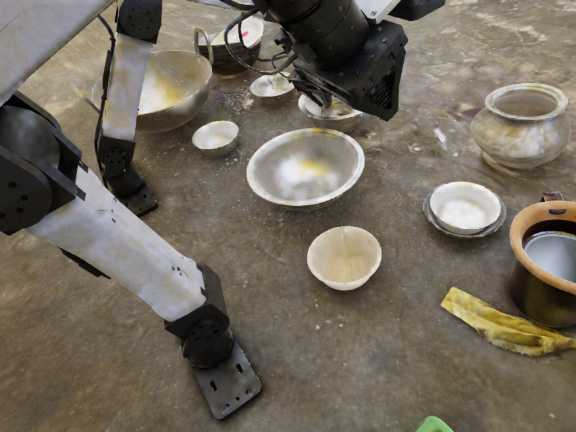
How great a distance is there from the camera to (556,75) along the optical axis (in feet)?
2.955

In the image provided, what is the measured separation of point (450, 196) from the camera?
2.200 ft

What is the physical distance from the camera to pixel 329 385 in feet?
1.667

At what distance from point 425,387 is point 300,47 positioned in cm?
42.9

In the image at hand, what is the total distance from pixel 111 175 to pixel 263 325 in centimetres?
45.1

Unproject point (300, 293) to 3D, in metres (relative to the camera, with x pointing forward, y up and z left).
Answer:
(0.612, -0.124, -0.021)

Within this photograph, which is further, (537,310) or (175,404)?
(175,404)

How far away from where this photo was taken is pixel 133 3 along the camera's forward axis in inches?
24.13

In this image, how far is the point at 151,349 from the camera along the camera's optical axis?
59.4cm

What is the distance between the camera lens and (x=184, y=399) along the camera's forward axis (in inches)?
20.94

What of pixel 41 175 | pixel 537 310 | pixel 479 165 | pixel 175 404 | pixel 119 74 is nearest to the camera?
pixel 41 175

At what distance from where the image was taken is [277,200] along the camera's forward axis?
663 mm

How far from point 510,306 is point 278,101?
725 mm

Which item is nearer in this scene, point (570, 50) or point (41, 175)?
point (41, 175)

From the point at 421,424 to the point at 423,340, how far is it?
0.141 metres

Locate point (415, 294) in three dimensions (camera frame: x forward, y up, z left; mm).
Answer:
(574, -119, -194)

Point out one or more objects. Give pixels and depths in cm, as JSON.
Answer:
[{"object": "cream container", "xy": [330, 262], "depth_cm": 63.9}, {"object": "brown plastic mug", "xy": [559, 266], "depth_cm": 47.9}, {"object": "yellow cloth", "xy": [525, 340], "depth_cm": 49.1}, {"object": "silver pot", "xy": [530, 133], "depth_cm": 62.9}, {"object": "large steel bowl", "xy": [300, 182], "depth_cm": 79.1}, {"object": "large metal bowl", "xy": [172, 96], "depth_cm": 108.9}]

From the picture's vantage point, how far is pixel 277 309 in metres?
0.601
